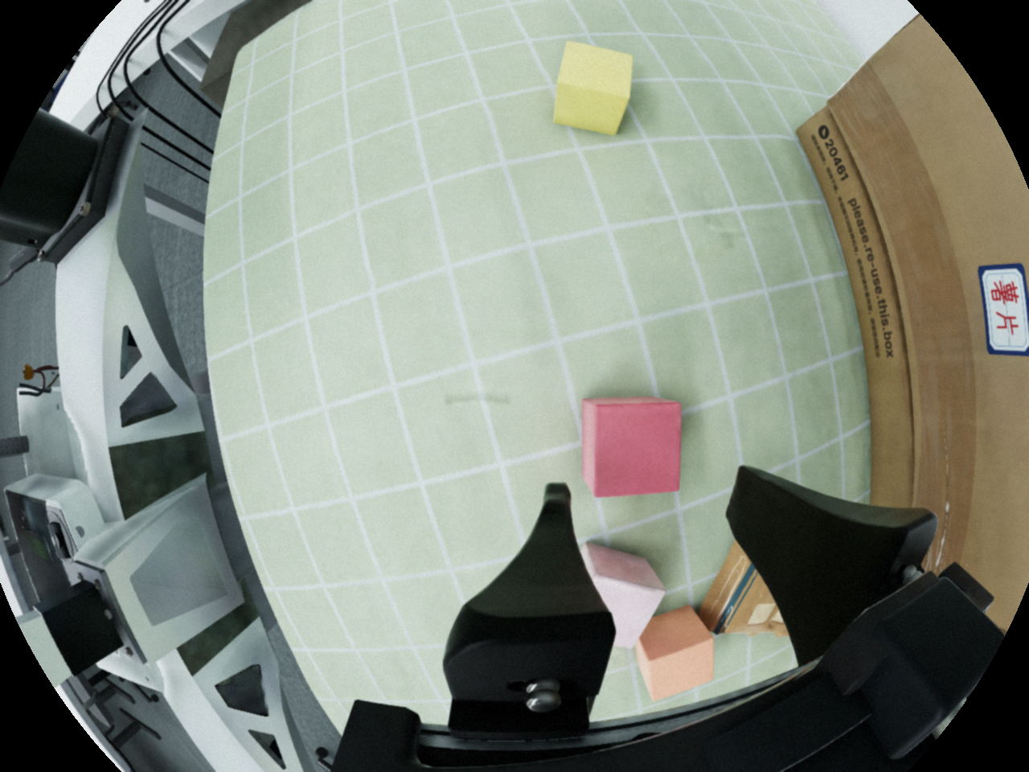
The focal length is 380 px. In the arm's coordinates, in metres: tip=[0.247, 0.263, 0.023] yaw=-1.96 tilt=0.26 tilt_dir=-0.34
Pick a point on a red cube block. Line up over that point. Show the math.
Red cube block: pixel (649, 433)
Going straight down, the gripper lands at: (635, 482)
Offset right in the picture ≈ 0.005 m
Offset up in the picture ≈ 0.018 m
Picture right, in the arm's axes = (cos(yaw), sin(yaw)) = (cos(-1.96), sin(-1.96)) = (-0.379, -0.925)
Picture up, in the arm's axes = (-sin(yaw), cos(yaw)) = (0.925, -0.379)
Move = offset right × picture right + offset up × picture up = 0.005 × (-0.379, -0.925) + 0.018 × (0.925, -0.379) = (0.015, -0.011) m
Target = tip + move = (0.247, 0.263) + (0.015, -0.011) = (0.262, 0.252) m
Length of the move = √(0.015² + (-0.011)²) = 0.019 m
Lined up before the move (within 0.02 m)? 0.019 < 0.02, so yes
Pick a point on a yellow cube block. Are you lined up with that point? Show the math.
Yellow cube block: pixel (596, 88)
Going straight down, the gripper lands at: (635, 482)
Offset right in the picture ≈ -0.004 m
Offset up in the picture ≈ 0.173 m
Picture right, in the arm's axes = (cos(yaw), sin(yaw)) = (cos(-1.96), sin(-1.96)) = (-0.379, -0.925)
Picture up, in the arm's axes = (-sin(yaw), cos(yaw)) = (0.925, -0.379)
Move = offset right × picture right + offset up × picture up = -0.004 × (-0.379, -0.925) + 0.173 × (0.925, -0.379) = (0.162, -0.062) m
Target = tip + move = (0.247, 0.263) + (0.162, -0.062) = (0.409, 0.201) m
Length of the move = √(0.162² + (-0.062)²) = 0.173 m
Lined up (within 0.02 m)? 0.173 ≥ 0.02, so no
